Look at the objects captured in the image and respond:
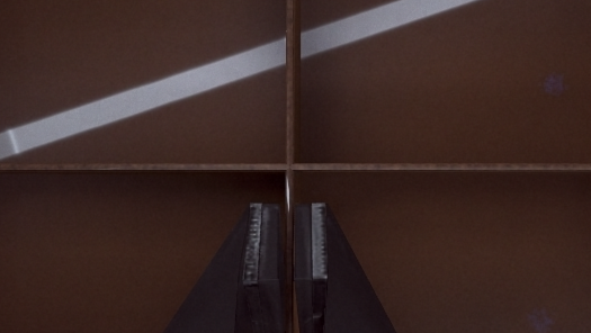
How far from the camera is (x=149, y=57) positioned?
0.149m

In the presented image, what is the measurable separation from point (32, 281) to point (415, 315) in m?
0.119

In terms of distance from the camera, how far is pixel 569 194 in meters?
0.142

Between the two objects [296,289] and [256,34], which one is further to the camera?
[256,34]

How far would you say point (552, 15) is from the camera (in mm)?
144

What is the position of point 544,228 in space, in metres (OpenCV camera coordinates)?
(0.077, 0.019, 0.142)

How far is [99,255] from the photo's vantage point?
148mm

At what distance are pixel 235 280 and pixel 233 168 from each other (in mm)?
28

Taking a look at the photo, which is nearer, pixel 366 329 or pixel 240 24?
pixel 366 329

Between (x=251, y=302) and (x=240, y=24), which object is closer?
(x=251, y=302)

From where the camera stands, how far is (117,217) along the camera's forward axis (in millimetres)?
148

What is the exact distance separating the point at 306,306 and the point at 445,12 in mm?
104

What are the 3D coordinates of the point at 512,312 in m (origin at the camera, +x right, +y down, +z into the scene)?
(0.067, 0.045, 0.142)

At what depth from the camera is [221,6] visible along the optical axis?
149 mm

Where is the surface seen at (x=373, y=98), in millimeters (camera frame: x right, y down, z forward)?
(25, -22, 146)

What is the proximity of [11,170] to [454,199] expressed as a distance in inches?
4.65

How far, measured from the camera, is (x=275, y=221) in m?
0.094

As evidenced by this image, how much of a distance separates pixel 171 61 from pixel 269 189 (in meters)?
0.051

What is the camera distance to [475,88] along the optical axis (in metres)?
0.145

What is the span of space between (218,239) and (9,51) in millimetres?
90

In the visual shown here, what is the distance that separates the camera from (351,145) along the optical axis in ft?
0.478
